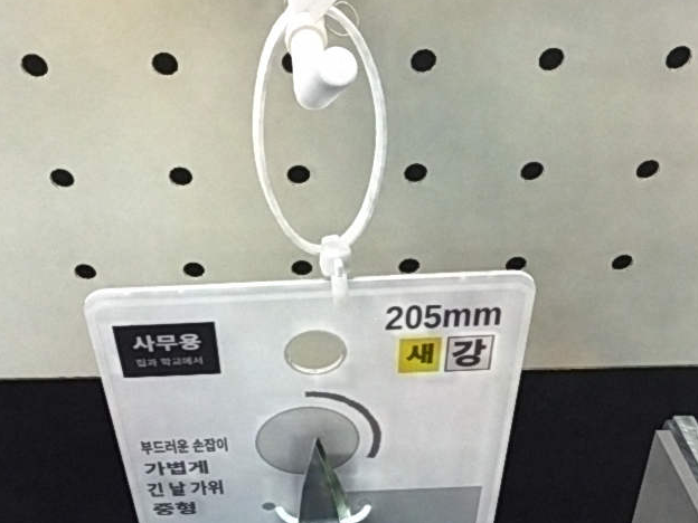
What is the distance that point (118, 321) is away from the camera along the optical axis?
13.0 cm

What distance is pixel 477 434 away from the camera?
15.3 cm

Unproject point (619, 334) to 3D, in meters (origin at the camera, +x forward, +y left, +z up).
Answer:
(0.236, -0.079, -0.021)

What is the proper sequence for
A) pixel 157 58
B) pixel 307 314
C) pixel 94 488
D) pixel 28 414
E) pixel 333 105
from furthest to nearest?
pixel 94 488
pixel 28 414
pixel 157 58
pixel 333 105
pixel 307 314

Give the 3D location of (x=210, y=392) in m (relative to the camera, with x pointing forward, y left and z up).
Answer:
(0.141, 0.024, -0.023)

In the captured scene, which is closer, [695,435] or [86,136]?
[695,435]

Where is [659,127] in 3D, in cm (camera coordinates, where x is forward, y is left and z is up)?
(19.6, -7.4, 3.2)

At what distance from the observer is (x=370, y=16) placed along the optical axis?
6.97 inches

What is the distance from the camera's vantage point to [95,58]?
7.09 inches

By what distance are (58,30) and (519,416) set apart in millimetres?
257

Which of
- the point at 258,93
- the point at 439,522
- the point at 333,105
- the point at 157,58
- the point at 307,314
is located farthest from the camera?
the point at 157,58

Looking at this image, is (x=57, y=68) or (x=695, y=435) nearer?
(x=695, y=435)

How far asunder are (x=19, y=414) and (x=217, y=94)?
0.22 m

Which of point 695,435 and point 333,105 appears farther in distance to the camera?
point 333,105

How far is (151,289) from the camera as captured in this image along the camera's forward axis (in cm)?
12.7

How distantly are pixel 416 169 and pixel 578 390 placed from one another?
0.13m

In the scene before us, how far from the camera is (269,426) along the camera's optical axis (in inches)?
5.81

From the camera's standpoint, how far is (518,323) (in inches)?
5.38

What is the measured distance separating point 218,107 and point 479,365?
8.9 cm

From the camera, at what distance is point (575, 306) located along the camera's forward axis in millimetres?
229

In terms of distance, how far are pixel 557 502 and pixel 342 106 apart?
0.28 metres

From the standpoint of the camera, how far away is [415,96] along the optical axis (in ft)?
0.62

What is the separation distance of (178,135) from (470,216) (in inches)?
2.99
